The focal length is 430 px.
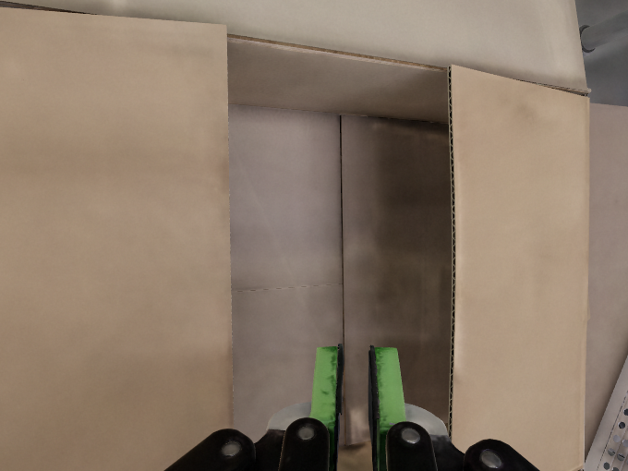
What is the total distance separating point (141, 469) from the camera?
16.3 centimetres

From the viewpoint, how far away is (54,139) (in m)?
0.16

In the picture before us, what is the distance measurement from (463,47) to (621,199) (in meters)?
0.30

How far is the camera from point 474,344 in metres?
0.22

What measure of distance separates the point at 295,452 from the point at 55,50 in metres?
0.15

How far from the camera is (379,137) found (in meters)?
0.32

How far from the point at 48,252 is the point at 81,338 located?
3.3 centimetres

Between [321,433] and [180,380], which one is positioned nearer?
[321,433]

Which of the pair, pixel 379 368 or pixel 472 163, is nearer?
pixel 379 368

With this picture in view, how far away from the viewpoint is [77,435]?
0.16 meters

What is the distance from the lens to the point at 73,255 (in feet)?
0.52

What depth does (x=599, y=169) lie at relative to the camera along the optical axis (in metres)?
0.41

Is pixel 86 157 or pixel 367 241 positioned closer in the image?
pixel 86 157

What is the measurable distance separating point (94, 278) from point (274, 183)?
15.3 centimetres

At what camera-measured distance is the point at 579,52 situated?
0.859ft

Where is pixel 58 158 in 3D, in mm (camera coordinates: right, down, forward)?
(-89, -27, 156)

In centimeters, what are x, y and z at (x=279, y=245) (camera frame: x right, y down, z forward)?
(-2.3, 0.7, 29.5)

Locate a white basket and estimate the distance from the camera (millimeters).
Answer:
(609, 437), 400 millimeters
